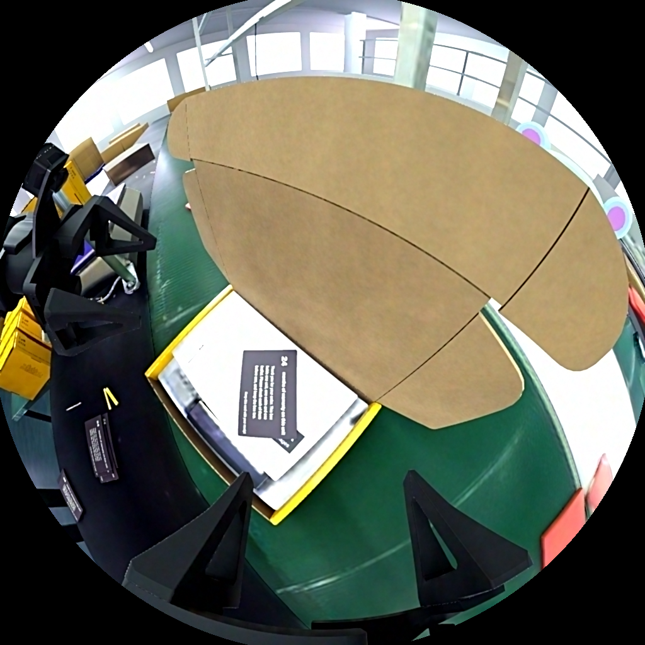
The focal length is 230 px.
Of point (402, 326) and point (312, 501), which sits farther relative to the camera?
point (312, 501)

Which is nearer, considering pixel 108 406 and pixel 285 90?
pixel 285 90

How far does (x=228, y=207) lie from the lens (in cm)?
12.7

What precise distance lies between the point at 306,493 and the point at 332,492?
56mm

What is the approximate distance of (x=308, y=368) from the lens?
20.4cm

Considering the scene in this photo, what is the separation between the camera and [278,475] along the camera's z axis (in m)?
0.161

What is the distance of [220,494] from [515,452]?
0.367 metres

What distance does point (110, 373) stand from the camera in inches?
9.32

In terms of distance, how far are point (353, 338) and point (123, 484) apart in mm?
359

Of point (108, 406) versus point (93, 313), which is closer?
point (93, 313)

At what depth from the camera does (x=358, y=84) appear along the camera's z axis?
0.040 meters

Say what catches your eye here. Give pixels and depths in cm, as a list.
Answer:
- open yellow box [305, 218]: 9.2 cm
- brown carton [113, 169]: 50.8 cm
- dark grey rectangle [268, 382]: 19.6 cm
- leaflet [212, 349]: 21.2 cm

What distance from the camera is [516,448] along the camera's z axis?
0.191m

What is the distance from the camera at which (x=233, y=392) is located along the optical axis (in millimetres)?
193

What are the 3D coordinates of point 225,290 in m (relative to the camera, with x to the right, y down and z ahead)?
(-0.108, -0.036, 0.238)

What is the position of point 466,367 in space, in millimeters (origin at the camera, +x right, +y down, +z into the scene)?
(63, 20, 85)

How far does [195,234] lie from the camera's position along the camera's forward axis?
0.356 m

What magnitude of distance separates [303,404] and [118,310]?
169 mm
